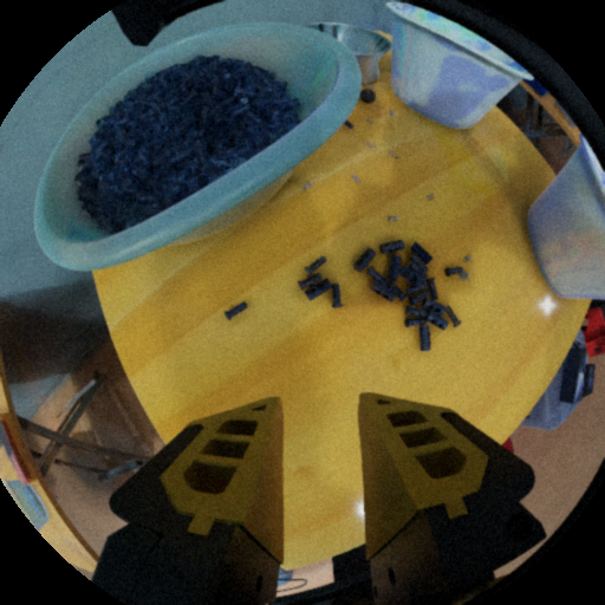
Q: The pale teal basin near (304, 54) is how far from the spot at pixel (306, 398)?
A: My estimate is 11.3 inches.
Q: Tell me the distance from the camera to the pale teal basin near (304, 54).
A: It's 5.2 inches away.
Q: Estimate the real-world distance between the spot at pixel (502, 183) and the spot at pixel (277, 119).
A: Close to 9.7 inches.
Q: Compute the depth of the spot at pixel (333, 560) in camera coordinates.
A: Around 7.2 inches.
